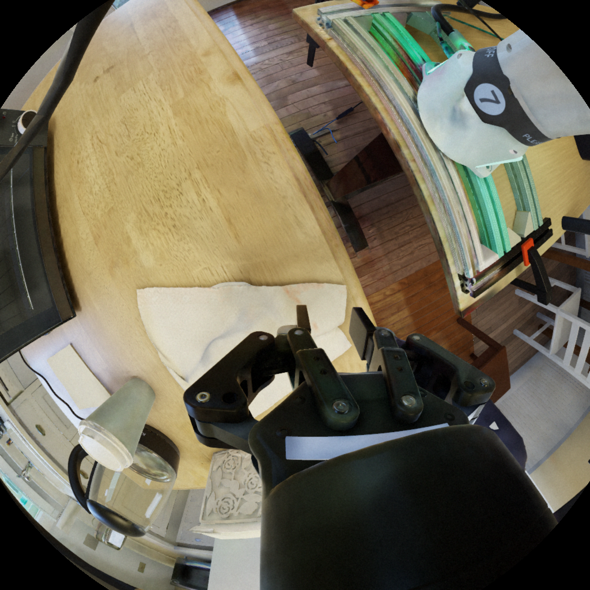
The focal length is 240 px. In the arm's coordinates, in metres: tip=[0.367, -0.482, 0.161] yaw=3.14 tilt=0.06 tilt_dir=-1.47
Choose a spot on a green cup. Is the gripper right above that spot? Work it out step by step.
Green cup: pixel (112, 415)
Where the gripper would land: (312, 278)
Error right in the image ~ -0.260 m
Error up in the image ~ -0.166 m
Image right, in the arm's axes = (cos(yaw), sin(yaw)) = (cos(3.14), sin(3.14)) = (-1.000, 0.002)
Image up, in the arm's axes = (-sin(yaw), cos(yaw)) = (-0.002, -1.000)
Move = error right * image right + error up * image up = -0.260 * (-1.000, 0.002) + (-0.166) * (-0.002, -1.000) = (0.260, 0.165) m
Target = tip + move = (0.367, -0.482) + (0.260, 0.165) = (0.627, -0.317) m
Length of the move = sqrt(0.260**2 + 0.165**2) = 0.308 m
Lined up (within 0.02 m)? 0.308 >= 0.02, so no
